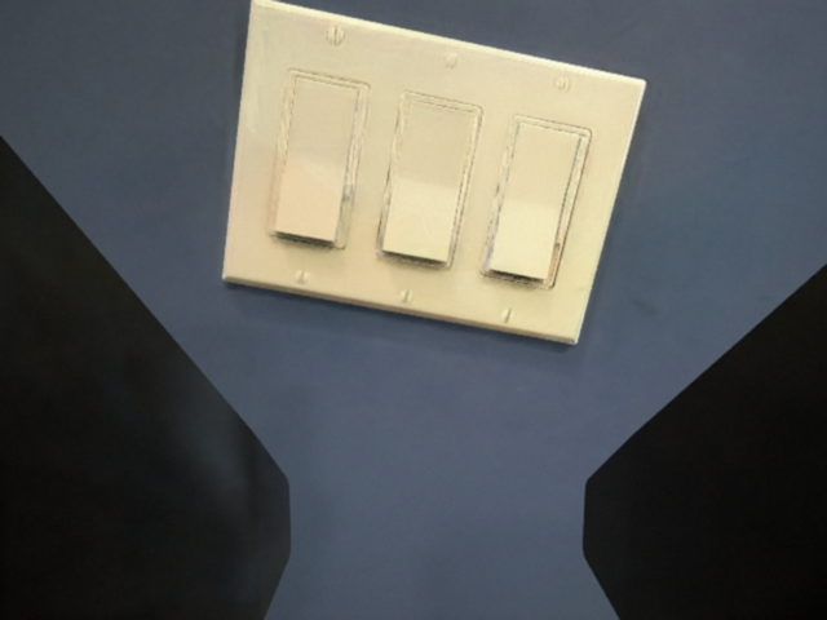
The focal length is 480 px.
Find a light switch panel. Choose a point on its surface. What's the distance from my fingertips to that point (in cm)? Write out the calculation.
Where the fingertips would meet: pixel (436, 513), depth ≈ 7.0 cm
Light switch panel: pixel (275, 52), depth ≈ 18.8 cm
Ahead = object depth - fingertip depth = 18.8 - 7.0 = 11.8 cm
Right of the fingertips ≈ -5.8 cm
Down from the fingertips ≈ -13.2 cm
Total distance = √(ahead² + right² + down²) = √(11.8² + (-5.8)² + (-13.2)²) = 18.6 cm
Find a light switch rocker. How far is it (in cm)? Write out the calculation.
Location: (539, 167)
Edge pixels: (516, 274), (549, 129)
Span in pixels = √((549 - 516)² + (274 - 129)²) = 149 px
Physical span ≈ 6.0 cm
Depth = focal length × physical span / span in pixels = 480 × 6.0 / 149 = 19.3 cm
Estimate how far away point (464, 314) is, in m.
0.21
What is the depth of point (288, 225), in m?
0.20
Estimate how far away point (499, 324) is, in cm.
21.2
